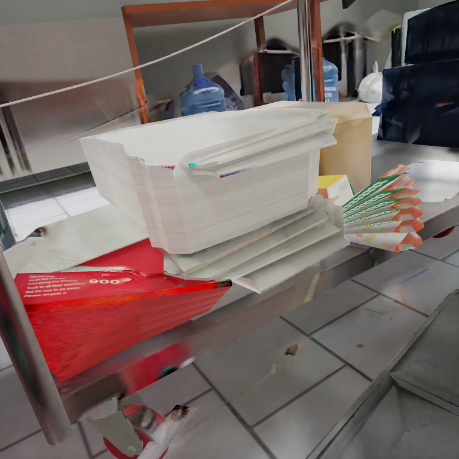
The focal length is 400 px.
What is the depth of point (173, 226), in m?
0.47
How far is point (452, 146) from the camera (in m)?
1.16
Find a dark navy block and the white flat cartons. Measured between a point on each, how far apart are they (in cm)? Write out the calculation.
Dark navy block: at (425, 91), depth ≈ 116.3 cm
White flat cartons: at (241, 150), depth ≈ 44.8 cm
Offset in the image plane ≈ 64.1 cm
Depth offset = 116.3 - 44.8 = 71.5 cm
Distance = sqrt(offset in the image plane^2 + depth offset^2) = sqrt(64.1^2 + 71.5^2) = 96.0 cm
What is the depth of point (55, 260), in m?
0.51
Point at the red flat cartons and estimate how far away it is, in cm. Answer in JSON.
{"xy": [113, 326], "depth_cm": 47.1}
